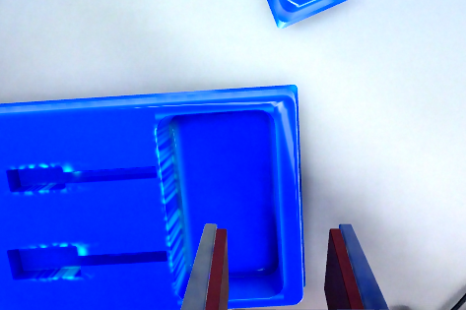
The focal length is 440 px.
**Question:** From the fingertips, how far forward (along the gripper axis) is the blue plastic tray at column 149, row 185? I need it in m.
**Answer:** 0.056

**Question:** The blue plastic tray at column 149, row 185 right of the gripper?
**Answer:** No

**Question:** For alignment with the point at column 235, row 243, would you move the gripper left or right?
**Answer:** left

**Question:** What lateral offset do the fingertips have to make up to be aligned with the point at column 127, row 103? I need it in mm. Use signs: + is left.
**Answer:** 59

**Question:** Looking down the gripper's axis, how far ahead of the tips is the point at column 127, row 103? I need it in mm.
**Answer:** 67

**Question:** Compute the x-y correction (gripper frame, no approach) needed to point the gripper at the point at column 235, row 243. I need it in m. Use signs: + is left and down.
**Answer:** [0.016, 0.044]

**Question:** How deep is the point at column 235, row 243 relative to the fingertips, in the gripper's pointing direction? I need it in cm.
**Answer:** 6.9

